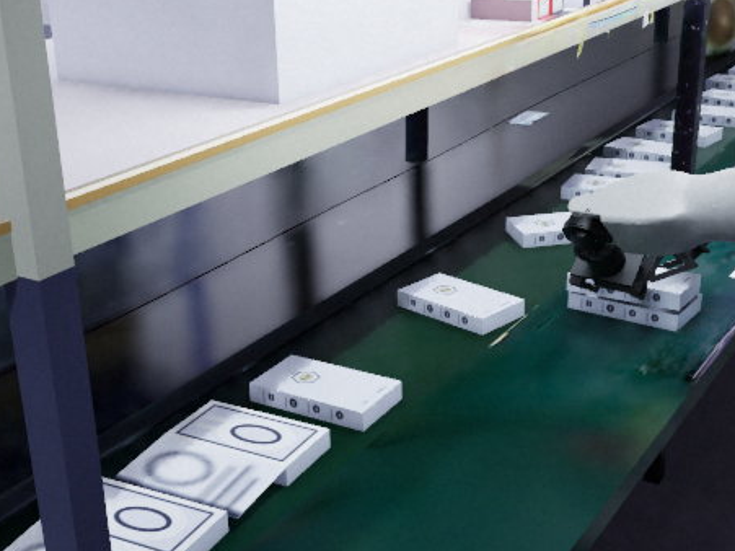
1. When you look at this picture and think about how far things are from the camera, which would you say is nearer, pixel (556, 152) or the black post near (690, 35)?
the black post near (690, 35)
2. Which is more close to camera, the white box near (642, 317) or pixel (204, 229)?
the white box near (642, 317)
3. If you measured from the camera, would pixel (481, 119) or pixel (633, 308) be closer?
pixel (633, 308)
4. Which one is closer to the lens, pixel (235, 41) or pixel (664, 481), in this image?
pixel (235, 41)
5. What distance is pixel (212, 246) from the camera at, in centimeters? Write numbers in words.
two hundred twenty-three centimetres
